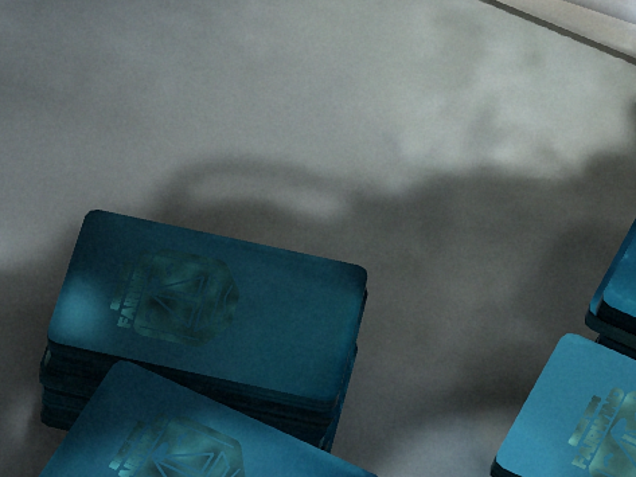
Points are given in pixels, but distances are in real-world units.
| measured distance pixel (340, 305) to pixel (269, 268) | 2.5 centimetres |
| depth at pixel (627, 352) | 86.3 centimetres |
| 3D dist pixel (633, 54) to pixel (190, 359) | 21.9 centimetres |
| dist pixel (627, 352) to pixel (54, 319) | 16.9 centimetres |
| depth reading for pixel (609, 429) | 82.5 centimetres |
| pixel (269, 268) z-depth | 90.1 centimetres |
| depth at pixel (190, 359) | 87.9 centimetres |
